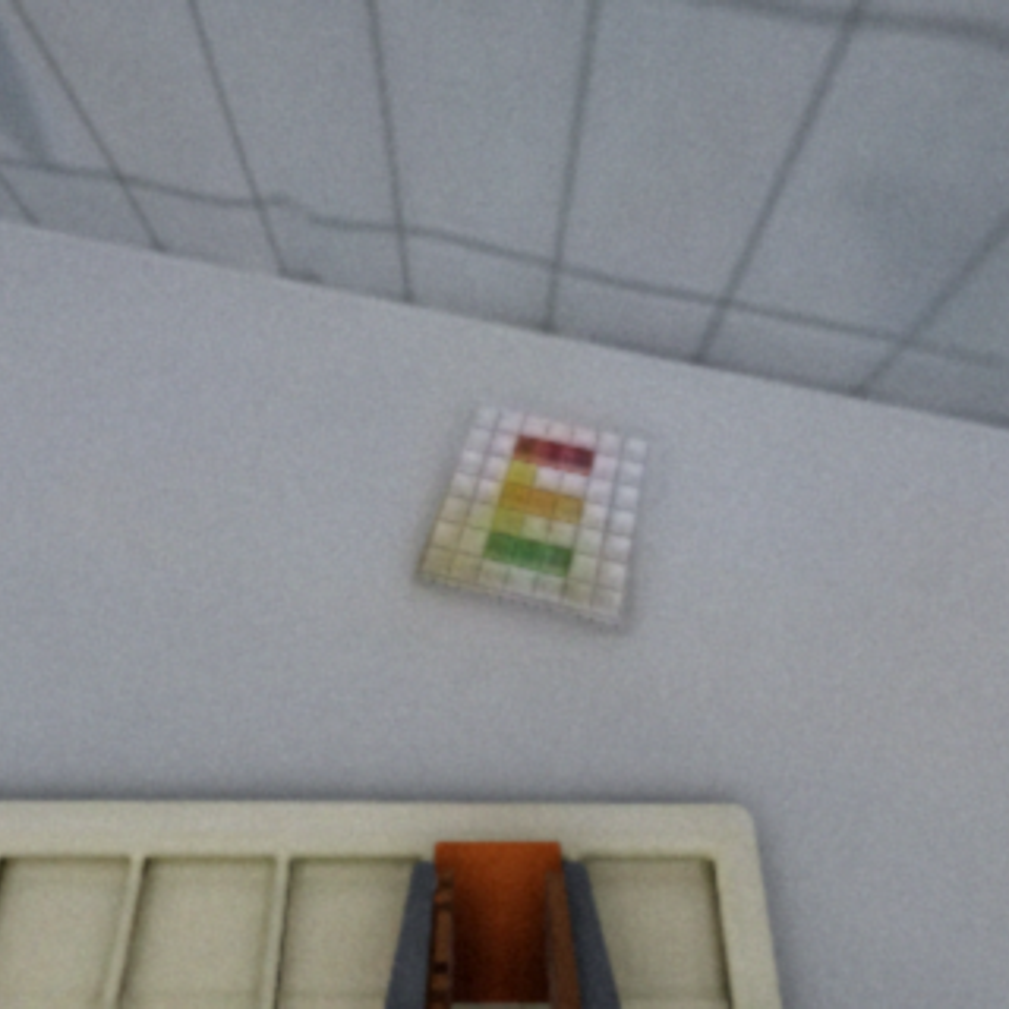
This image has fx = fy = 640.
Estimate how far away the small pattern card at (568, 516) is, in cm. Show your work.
Physical size ≈ 5.0 cm
Edge pixels: (445, 487), (636, 533)
Size in the image = √((636 − 445)² + (533 − 487)²) = 196 px
Distance from the camera = focal length × physical size ÷ size in the image = 640 × 5.0 ÷ 196 = 16.3 cm
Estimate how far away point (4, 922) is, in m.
0.126
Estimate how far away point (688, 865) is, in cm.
13.0
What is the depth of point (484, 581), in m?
0.156
